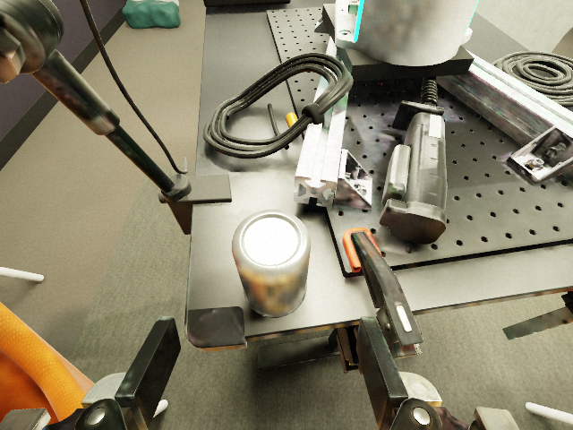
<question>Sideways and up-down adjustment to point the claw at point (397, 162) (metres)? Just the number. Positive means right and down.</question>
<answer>0.116, -0.040</answer>
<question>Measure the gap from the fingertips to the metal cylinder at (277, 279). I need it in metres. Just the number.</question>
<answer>0.028</answer>
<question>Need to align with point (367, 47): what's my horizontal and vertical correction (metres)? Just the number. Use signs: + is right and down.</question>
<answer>0.112, -0.153</answer>
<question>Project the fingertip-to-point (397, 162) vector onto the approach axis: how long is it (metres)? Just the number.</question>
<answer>0.153</answer>
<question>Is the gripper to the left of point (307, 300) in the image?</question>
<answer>Yes</answer>
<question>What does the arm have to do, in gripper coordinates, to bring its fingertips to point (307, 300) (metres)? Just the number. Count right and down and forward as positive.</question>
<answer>0.027, 0.064, 0.078</answer>
